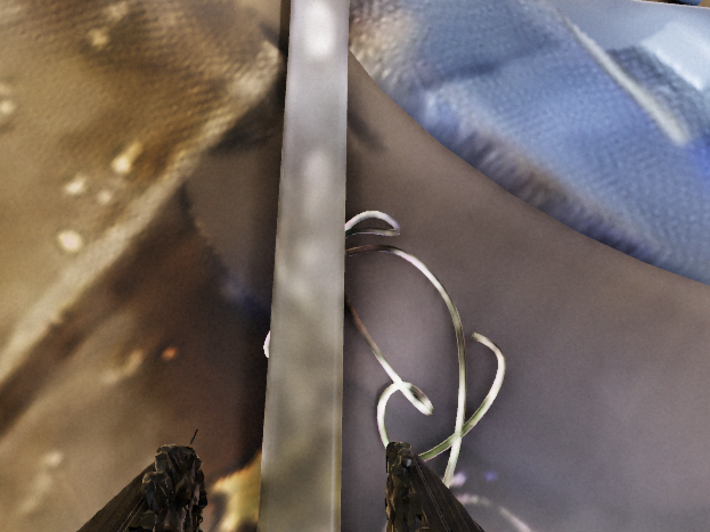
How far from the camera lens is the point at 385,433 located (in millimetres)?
139

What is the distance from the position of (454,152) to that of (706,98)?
5.8 centimetres

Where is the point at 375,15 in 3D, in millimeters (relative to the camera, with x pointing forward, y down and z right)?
(148, -60, 5)

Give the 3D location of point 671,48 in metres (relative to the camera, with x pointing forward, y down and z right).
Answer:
(0.147, -0.051, 0.074)

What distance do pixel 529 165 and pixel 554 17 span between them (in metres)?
0.037

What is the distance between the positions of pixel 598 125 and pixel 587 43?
2.1cm

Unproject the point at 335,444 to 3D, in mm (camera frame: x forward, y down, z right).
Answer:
(133, 37, -4)

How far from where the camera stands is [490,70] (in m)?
0.142

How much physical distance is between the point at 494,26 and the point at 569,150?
0.110ft

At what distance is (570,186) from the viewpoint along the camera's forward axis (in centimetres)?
14.2

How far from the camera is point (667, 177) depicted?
0.143 meters

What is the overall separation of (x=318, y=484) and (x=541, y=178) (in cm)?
8.3

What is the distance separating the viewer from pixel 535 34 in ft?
0.478

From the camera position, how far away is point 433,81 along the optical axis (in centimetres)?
14.2

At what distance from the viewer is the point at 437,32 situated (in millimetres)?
142

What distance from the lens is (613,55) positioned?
147 millimetres

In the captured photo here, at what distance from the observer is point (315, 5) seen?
0.477 feet

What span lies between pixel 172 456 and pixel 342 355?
0.196 ft
